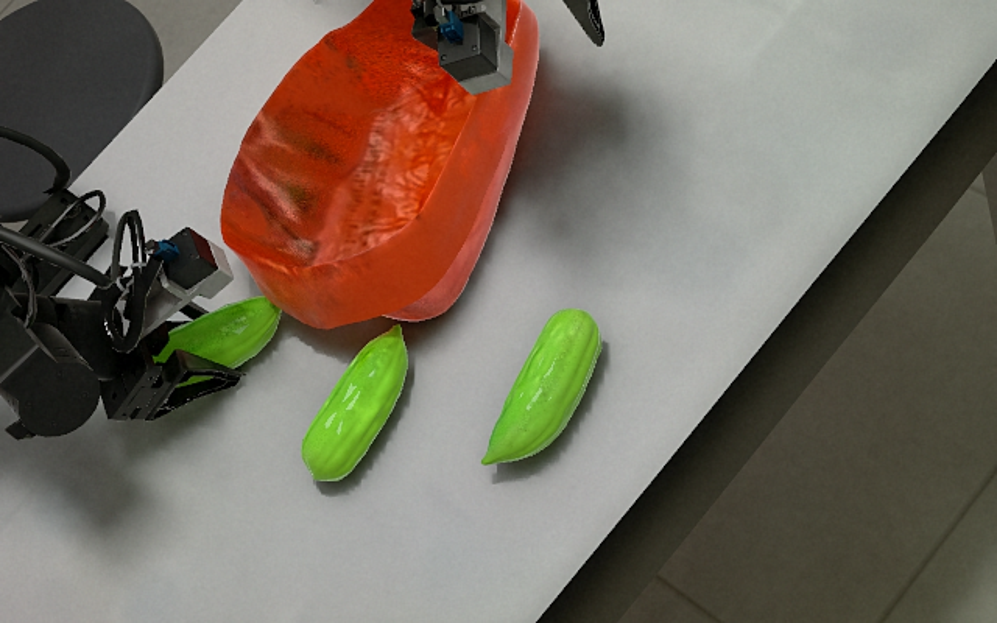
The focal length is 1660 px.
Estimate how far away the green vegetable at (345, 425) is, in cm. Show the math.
Actual span ≈ 12.0 cm
Opposite edges: (313, 477), (403, 336)
Span in pixels = √((403 - 313)² + (477 - 336)²) = 167 px
Distance from the camera = focal length × actual span / span in pixels = 1660 × 12.0 / 167 = 119.3 cm
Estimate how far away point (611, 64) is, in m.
1.292
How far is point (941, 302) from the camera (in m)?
1.917
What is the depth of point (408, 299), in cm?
117.1
